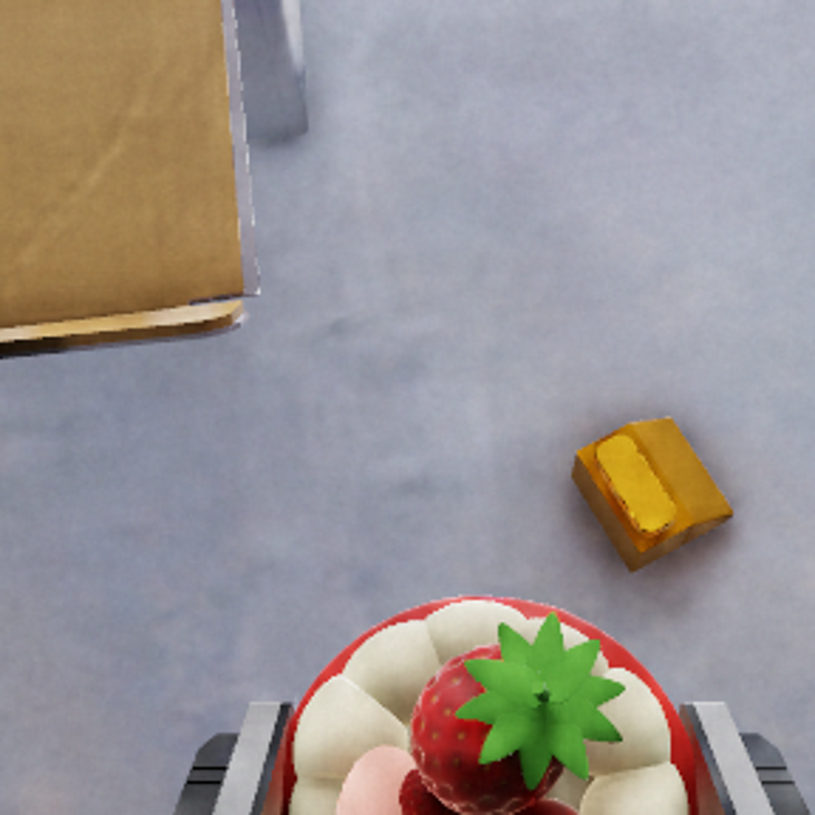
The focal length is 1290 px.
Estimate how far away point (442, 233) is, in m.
0.38
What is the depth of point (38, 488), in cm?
35.3
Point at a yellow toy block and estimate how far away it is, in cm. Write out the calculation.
Position in the image: (666, 490)
Endpoints: (614, 433), (684, 546)
Size in the image = √((684 − 614)² + (546 − 433)²) = 133 px
Actual size ≈ 3.6 cm
Distance from the camera = focal length × actual size ÷ size in the image = 1290 × 3.6 ÷ 133 = 34.9 cm
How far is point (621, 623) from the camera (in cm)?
33.7
